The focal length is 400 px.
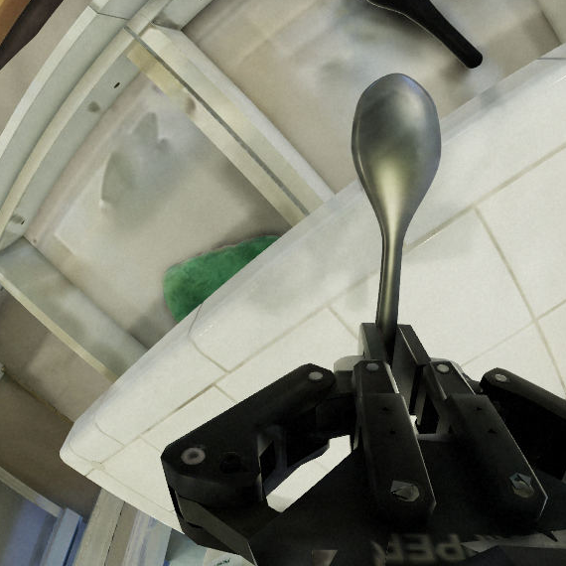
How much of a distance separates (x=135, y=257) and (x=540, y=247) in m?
0.412

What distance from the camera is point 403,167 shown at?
0.453 ft

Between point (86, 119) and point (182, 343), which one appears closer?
point (182, 343)

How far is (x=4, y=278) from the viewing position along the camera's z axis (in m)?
0.399

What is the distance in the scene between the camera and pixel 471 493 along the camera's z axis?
7.0cm

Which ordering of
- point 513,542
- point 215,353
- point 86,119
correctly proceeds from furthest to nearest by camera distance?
point 86,119, point 215,353, point 513,542

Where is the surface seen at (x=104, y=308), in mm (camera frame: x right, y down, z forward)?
(-235, 28, 496)

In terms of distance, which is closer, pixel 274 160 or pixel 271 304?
pixel 271 304

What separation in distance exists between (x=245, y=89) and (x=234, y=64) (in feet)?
0.094

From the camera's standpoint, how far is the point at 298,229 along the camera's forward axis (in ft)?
0.892

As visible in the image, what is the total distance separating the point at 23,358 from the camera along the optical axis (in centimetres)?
156.9

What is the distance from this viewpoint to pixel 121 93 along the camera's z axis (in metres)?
0.367

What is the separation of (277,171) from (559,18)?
1.043 ft

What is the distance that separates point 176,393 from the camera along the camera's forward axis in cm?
30.8

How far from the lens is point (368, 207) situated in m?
0.224

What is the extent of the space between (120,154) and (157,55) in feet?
0.439

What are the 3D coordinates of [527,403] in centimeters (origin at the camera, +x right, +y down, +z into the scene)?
(7.3, 3.4, 10.1)
